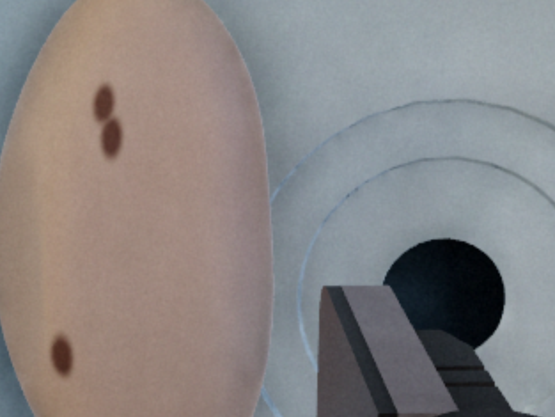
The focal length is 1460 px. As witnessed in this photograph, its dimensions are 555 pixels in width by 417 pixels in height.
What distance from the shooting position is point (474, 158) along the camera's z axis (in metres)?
0.210

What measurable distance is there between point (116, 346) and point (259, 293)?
0.021 meters

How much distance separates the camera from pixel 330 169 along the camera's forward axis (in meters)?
0.209

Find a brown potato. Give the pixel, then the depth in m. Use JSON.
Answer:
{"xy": [174, 196], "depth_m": 0.181}

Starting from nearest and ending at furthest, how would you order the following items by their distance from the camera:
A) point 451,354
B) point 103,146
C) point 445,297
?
point 451,354, point 103,146, point 445,297

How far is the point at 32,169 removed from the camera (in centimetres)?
17.8

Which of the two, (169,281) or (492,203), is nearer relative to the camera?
(169,281)

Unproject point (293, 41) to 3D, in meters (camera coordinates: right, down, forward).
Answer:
(0.002, -0.023, 0.203)

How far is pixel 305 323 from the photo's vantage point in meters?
0.215

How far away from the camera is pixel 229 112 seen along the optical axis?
0.602 ft

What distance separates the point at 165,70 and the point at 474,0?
1.90 inches

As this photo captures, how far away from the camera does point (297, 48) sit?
203mm

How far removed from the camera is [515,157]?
210mm

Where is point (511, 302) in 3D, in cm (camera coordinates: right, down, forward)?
(3.4, 1.4, 21.7)

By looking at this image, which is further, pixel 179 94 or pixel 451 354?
pixel 179 94

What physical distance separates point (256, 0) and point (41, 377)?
5.9 cm

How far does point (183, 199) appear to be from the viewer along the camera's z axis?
181 mm
